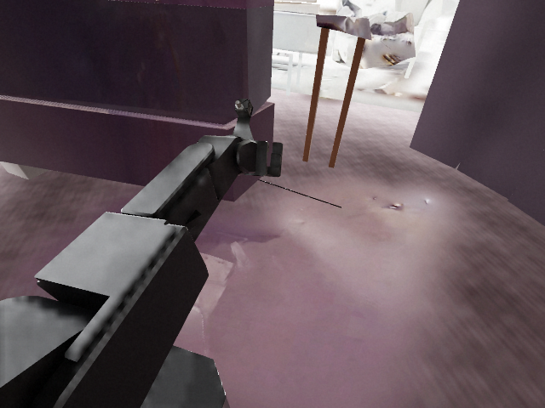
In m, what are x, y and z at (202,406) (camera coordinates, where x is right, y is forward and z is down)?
(-0.157, 0.549, 0.455)

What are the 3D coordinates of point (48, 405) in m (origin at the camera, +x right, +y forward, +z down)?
(-0.117, 0.128, 0.105)

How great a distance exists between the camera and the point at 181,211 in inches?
10.46

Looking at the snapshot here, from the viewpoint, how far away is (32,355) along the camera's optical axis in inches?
5.38

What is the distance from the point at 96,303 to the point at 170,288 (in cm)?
5.3

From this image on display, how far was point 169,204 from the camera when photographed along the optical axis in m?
0.256

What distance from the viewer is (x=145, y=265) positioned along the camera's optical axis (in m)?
0.187

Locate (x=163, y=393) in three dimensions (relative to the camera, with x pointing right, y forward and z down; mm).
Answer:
(-252, 564, 436)

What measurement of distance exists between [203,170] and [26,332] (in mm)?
209

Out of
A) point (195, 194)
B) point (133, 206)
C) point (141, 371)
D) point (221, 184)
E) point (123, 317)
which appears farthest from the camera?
point (221, 184)

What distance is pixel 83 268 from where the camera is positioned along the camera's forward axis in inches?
7.49

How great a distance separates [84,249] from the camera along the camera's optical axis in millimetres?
205

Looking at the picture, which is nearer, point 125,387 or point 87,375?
point 87,375

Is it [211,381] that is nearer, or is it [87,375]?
[87,375]

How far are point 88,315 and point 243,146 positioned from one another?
286 millimetres

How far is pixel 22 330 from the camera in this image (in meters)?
0.154

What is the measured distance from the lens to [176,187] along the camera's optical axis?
0.268 metres

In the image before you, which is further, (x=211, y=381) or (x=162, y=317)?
(x=211, y=381)

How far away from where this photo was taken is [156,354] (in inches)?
7.76

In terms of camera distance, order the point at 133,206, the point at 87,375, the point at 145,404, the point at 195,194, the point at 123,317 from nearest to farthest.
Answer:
the point at 87,375 → the point at 123,317 → the point at 133,206 → the point at 195,194 → the point at 145,404

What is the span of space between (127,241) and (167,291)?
0.055m

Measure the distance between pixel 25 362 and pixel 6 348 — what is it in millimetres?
20

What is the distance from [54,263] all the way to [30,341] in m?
0.068
